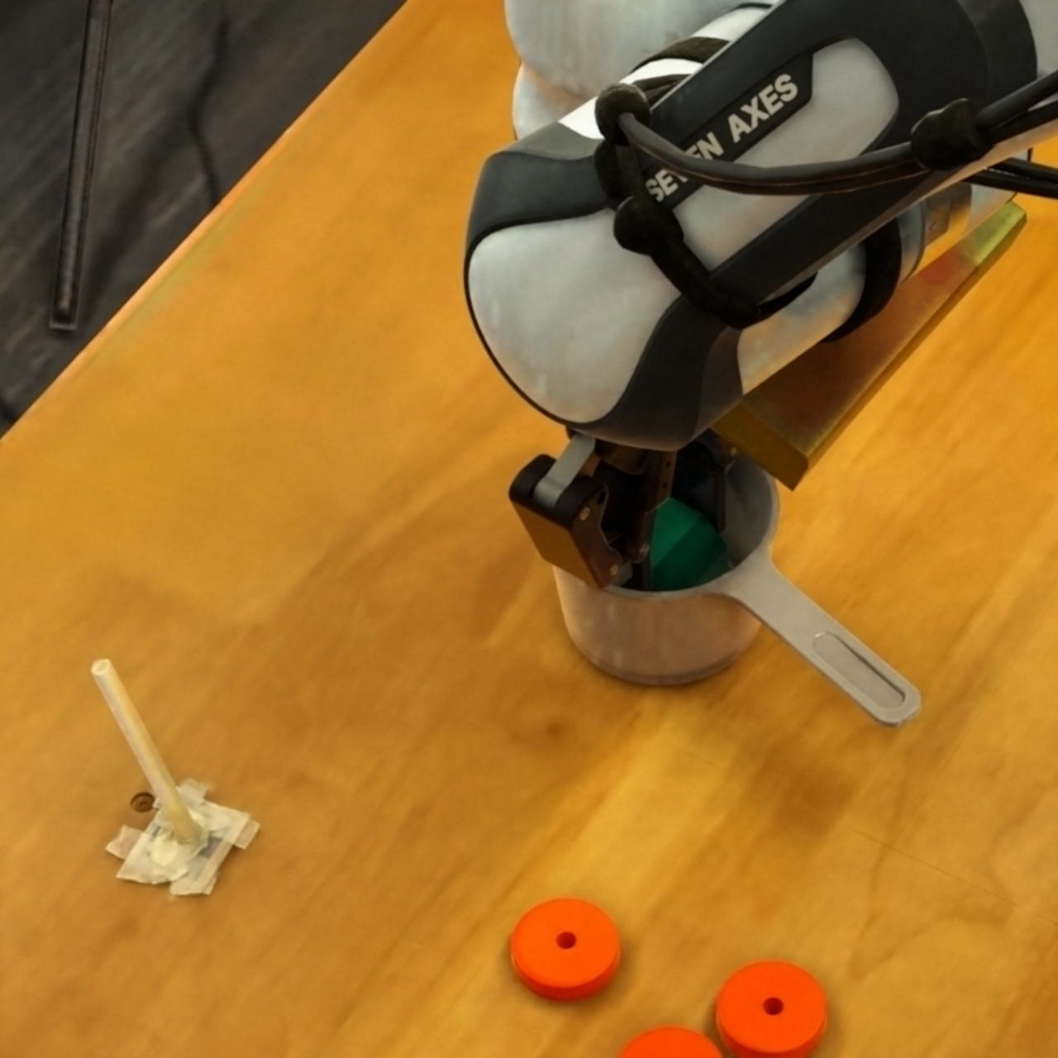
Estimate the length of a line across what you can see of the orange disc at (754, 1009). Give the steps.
True size ≈ 3.7 cm
Edge pixels: (716, 1009), (826, 1009)
Apparent size = 826 − 716 = 110 px
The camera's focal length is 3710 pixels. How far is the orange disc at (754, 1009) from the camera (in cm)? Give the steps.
Depth = focal length × true size / apparent size = 3710 × 3.7 / 110 = 124.8 cm
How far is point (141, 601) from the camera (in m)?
1.403
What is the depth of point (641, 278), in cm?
101.4
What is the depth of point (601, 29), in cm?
111.4
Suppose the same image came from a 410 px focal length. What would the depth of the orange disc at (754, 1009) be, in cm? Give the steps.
Depth = focal length × true size / apparent size = 410 × 3.7 / 110 = 13.8 cm
